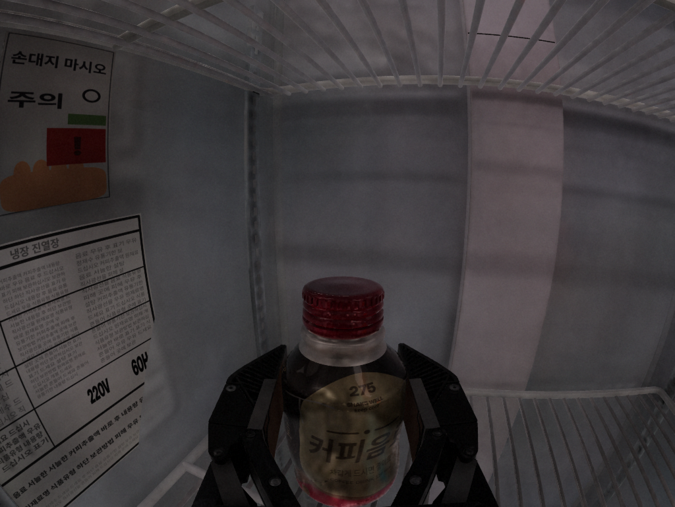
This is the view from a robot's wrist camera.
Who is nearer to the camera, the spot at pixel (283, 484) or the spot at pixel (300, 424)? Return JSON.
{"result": "spot at pixel (283, 484)"}

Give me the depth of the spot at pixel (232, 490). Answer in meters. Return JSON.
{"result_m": 0.083}

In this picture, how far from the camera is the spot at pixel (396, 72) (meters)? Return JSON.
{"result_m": 0.207}

